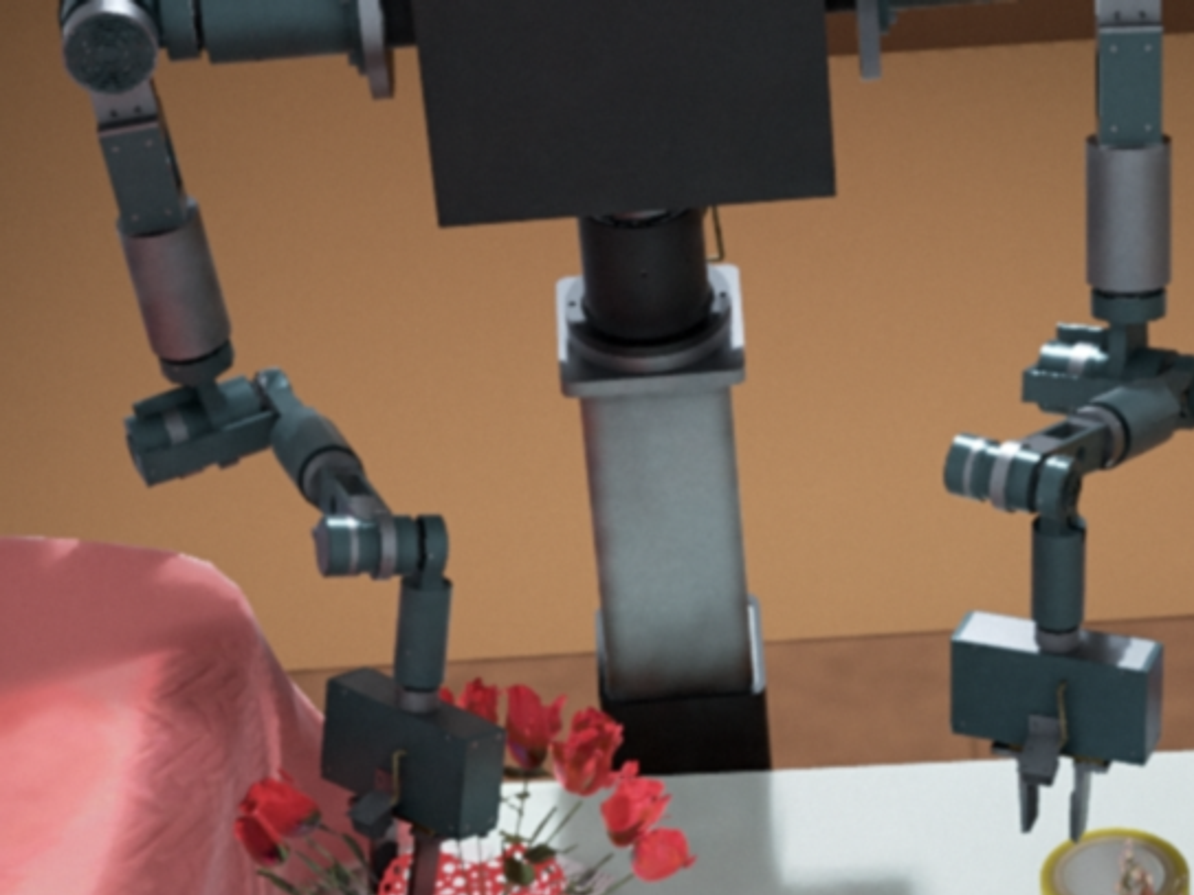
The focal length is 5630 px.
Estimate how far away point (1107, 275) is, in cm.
433.8
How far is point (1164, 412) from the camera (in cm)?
426.0
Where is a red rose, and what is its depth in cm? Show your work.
Position in the image: (638, 805)
Endpoints: (609, 838), (652, 780)
Size in pixels = √((652 − 609)² + (838 − 780)²) = 72 px
Actual size ≈ 5.6 cm
Depth = focal length × actual size / size in pixels = 5630 × 5.6 / 72 = 437.9 cm
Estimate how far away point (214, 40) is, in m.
4.31
